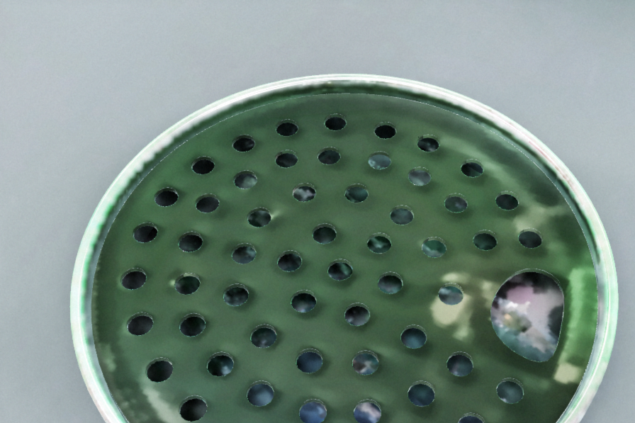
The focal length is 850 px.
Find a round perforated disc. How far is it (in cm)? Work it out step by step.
Location: (388, 258)
Endpoints: (70, 308), (617, 308)
Apparent size = 617 - 70 = 547 px
Real size: about 8.9 cm
Depth = focal length * real size / apparent size = 850 * 8.9 / 547 = 13.8 cm
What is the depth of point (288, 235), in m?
0.147
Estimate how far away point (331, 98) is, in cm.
16.6
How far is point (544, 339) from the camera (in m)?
0.151
